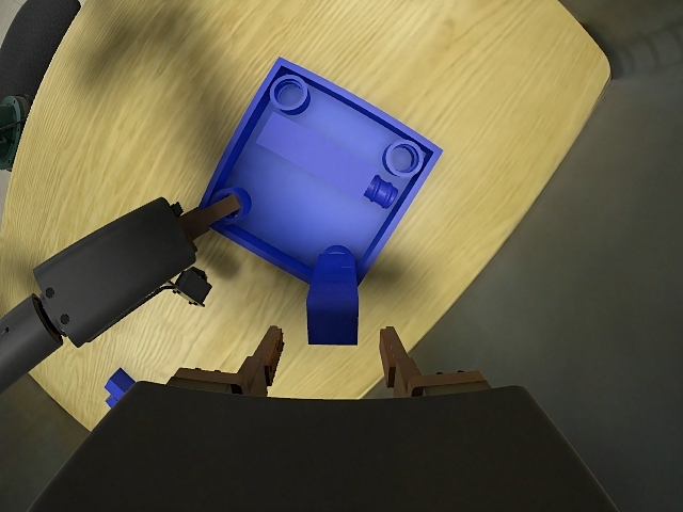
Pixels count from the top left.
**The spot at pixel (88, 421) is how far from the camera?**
15.4 inches.

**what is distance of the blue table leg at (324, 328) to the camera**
The camera is 7.0 inches from the blue table leg at (324, 328).

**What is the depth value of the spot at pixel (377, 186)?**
9.8 inches.

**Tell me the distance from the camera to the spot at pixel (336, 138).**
I'd estimate 10.4 inches.

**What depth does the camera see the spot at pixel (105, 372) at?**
13.8 inches from the camera.

